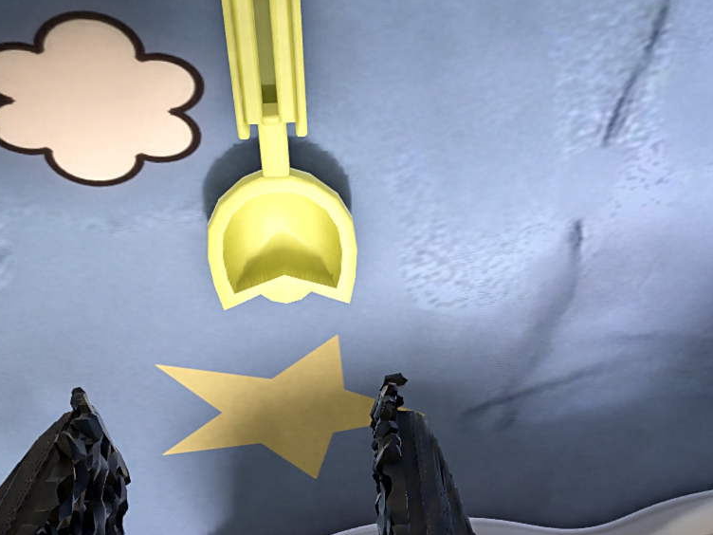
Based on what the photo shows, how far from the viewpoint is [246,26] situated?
144 millimetres

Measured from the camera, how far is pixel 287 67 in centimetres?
15.0

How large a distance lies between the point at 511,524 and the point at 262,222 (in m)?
0.134

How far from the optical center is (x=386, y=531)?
106 mm

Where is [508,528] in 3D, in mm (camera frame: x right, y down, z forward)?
(37, 63, 266)

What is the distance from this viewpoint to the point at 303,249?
0.184 metres

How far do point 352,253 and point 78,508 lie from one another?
0.080m

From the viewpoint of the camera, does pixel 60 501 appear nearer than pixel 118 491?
Yes

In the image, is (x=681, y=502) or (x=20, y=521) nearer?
(x=20, y=521)

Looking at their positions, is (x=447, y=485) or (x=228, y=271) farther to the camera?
(x=228, y=271)

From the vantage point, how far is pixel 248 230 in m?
0.180

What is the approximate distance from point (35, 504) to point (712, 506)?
0.645 feet

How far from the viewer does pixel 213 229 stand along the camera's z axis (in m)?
0.174

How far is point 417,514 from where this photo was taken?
101mm

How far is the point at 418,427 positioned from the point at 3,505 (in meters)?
0.041

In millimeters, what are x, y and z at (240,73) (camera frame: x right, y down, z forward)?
(-16, -26, 150)

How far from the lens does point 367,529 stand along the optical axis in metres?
0.273
